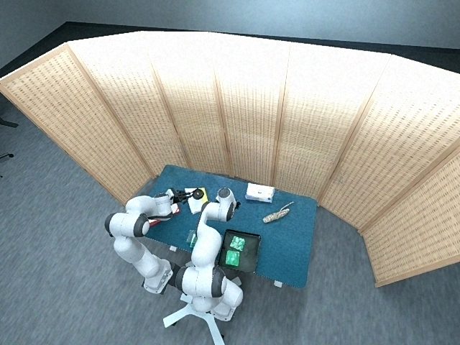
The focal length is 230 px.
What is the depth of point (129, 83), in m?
1.823
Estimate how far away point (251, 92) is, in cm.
166.6
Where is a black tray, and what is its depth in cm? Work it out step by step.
Location: (249, 249)
Edge pixels: (236, 270), (243, 232)
Span in the image = sqrt((243 - 236)**2 + (270 - 232)**2) = 39 px
True span ~ 27.2 cm
Distance from the camera = focal length * true span / span in the image = 230 * 27.2 / 39 = 160.4 cm
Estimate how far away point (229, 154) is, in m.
2.452
